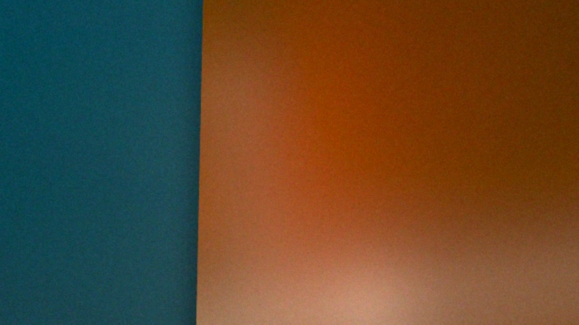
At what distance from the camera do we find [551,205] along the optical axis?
0.122 metres

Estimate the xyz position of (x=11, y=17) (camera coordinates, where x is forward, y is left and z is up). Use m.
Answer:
(0.131, 0.053, 0.027)

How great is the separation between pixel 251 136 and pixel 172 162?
15 millimetres

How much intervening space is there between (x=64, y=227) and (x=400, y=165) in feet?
0.196

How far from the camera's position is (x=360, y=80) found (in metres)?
0.127

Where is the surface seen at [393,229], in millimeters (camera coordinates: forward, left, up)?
(119, -18, -12)

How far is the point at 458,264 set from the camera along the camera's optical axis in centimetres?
11.8

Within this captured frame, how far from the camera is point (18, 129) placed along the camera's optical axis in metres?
0.125

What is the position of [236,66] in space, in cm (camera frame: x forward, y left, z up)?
(12.7, 1.0, 1.8)

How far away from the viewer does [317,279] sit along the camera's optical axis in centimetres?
11.6

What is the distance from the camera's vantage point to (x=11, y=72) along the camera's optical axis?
12.8cm

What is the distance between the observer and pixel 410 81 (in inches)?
5.03

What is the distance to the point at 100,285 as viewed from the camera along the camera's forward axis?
117mm

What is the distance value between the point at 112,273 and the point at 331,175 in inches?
1.63

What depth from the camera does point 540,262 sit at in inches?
4.70

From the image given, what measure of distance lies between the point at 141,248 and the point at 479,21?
7.6 centimetres

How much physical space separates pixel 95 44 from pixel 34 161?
0.025m
